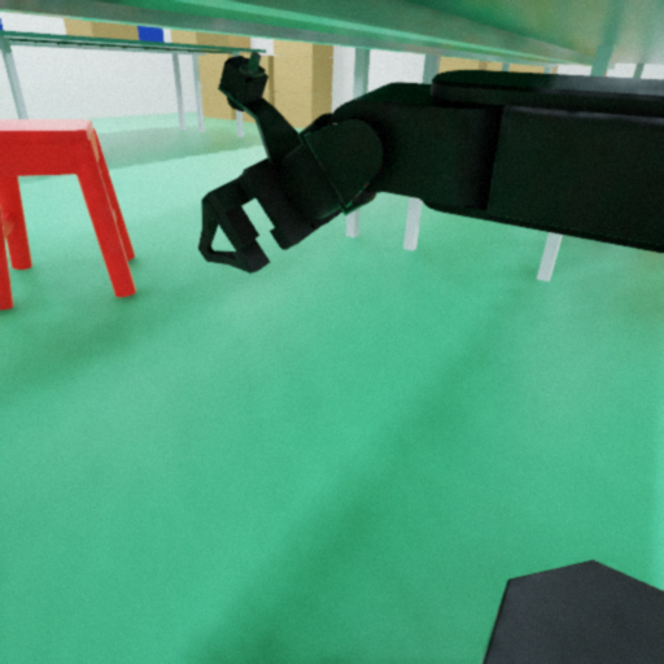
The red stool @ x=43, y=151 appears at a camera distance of 1243 mm.
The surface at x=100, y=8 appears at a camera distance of 648 mm.
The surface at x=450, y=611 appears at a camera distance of 646 mm.
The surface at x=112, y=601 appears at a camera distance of 642 mm.
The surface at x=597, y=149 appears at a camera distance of 246 mm.
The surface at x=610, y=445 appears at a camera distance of 949 mm.
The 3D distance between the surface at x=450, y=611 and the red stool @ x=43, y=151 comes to 1376 mm.
